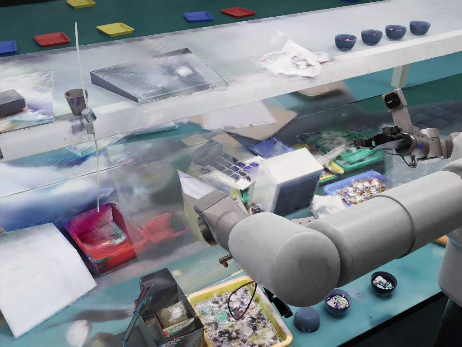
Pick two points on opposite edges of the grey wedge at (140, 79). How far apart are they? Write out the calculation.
Physical span: about 25.9 cm
Edge pixels: (101, 87), (208, 66)
Span in the image = sqrt((208 - 101)^2 + (87 - 66)^2) = 109 px
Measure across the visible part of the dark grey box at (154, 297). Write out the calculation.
Physical span: about 14.3 cm
Edge pixels: (144, 276), (174, 337)
Span in the image = sqrt((174 - 144)^2 + (337 - 276)^2) = 68 px
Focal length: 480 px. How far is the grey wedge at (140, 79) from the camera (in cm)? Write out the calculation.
Distance = focal length * physical span / span in the image = 480 * 25.9 / 109 = 114.1 cm
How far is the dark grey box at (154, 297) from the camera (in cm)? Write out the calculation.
Distance = focal length * physical span / span in the image = 480 * 14.3 / 68 = 100.9 cm
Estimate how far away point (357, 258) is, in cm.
54.1
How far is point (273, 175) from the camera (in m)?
1.173
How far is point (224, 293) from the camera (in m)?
1.159
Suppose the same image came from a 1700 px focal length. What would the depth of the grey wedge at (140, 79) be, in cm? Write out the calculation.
Distance = focal length * physical span / span in the image = 1700 * 25.9 / 109 = 403.9 cm
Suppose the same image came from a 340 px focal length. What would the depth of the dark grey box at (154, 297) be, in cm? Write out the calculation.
Distance = focal length * physical span / span in the image = 340 * 14.3 / 68 = 71.5 cm
